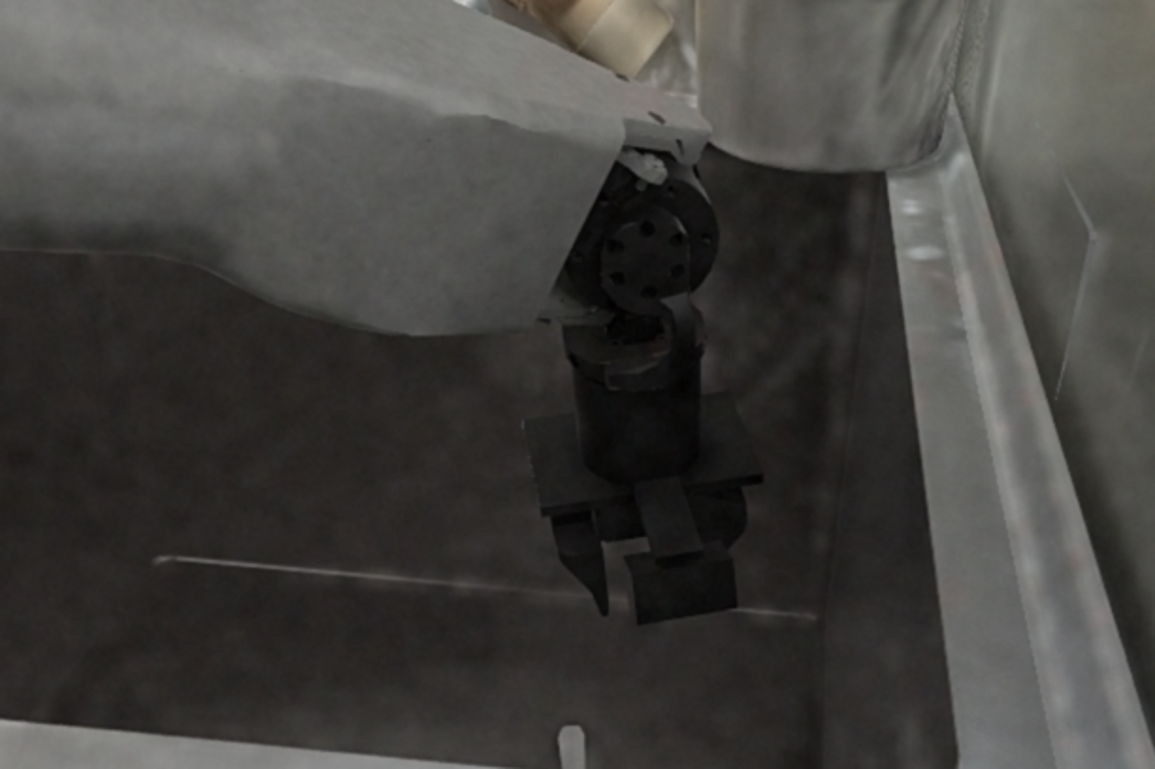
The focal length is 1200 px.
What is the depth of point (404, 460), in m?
0.841
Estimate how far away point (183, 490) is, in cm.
87.1
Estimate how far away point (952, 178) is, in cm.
65.0
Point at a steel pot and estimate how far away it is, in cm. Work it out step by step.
Position in the image: (813, 23)
Endpoints: (695, 49), (959, 49)
Size in pixels = 959 - 695 = 264 px
True size ≈ 14.4 cm
Depth = focal length * true size / size in pixels = 1200 * 14.4 / 264 = 65.5 cm
